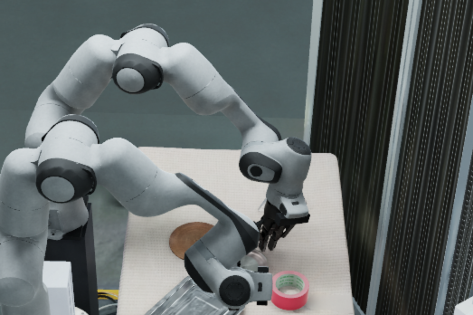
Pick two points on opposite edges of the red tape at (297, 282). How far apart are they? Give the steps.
Actual size ≈ 11.1 cm
Edge pixels: (288, 310), (291, 270)
Size in pixels = √((291 − 288)² + (310 − 270)²) = 40 px
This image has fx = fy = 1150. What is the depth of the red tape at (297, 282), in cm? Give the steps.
Distance from the camera = focal length × actual size / size in pixels = 1150 × 11.1 / 40 = 319.1 cm
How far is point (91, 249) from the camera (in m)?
3.310
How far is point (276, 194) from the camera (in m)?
2.975
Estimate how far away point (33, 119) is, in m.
2.892
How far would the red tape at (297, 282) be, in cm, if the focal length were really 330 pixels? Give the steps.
Distance from the camera = focal length × actual size / size in pixels = 330 × 11.1 / 40 = 91.6 cm
